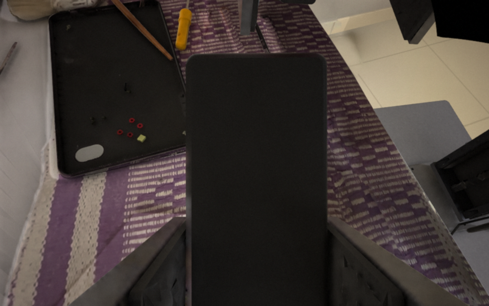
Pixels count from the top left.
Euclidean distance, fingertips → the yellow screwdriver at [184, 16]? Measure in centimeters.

Around 30.3 cm.

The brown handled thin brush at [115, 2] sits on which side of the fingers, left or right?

Left.

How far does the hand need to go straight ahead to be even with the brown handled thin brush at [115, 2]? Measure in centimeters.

Around 24.1 cm.

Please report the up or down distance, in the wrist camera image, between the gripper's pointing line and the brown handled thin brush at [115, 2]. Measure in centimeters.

19.7 cm up.

